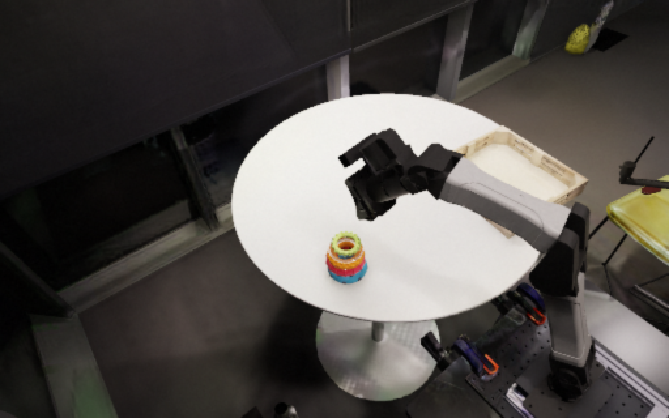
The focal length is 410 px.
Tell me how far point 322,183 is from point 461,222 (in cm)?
41.3

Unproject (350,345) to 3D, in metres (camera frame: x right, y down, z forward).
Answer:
(0.078, 0.653, 1.967)

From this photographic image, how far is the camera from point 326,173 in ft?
4.11

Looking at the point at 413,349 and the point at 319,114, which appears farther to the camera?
the point at 413,349

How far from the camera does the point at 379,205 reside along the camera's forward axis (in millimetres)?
819

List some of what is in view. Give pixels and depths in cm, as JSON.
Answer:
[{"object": "light green ring", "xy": [353, 250], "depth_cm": 91.4}, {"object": "blue ring", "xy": [354, 280], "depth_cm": 96.8}, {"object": "red ring", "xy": [336, 271], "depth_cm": 95.2}]

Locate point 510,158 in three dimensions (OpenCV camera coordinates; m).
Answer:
(0.530, -0.152, 1.241)

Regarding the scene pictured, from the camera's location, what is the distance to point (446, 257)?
1.02 m

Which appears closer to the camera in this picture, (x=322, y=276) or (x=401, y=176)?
(x=401, y=176)

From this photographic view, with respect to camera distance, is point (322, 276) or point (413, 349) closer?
point (322, 276)

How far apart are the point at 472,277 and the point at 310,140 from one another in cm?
68.4

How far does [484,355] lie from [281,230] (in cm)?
58.1

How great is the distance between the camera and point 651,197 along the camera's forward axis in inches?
59.70

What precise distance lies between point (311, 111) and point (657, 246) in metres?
1.26

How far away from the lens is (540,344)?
959 millimetres

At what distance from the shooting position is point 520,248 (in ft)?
3.36

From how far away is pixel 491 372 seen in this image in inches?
35.82

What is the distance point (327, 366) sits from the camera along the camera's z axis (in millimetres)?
1907
